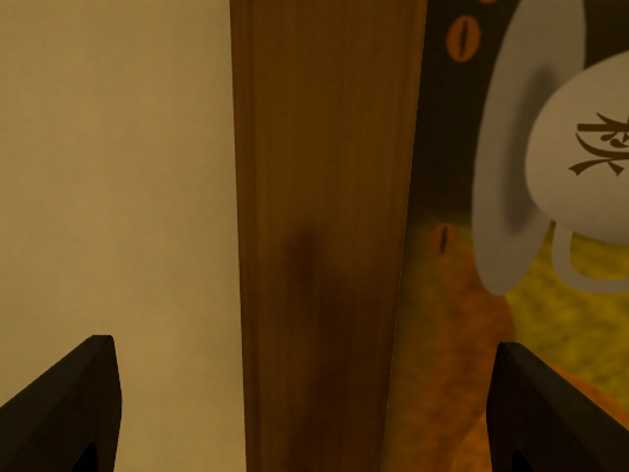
In the comparison between the spot at (34,371) and the spot at (365,399), the closer to the camera is the spot at (365,399).
The spot at (35,372) sits 20.7 cm from the camera.
The direct distance between the spot at (34,371) and the spot at (130,316) works out to 3.4 cm.
Between the spot at (130,316) and the spot at (279,91), the one closer to the camera is the spot at (279,91).
As for the spot at (227,256) and the spot at (254,126), the farther away is the spot at (227,256).
The straight-line distance between the spot at (279,91) and the spot at (35,372) is 13.5 cm.
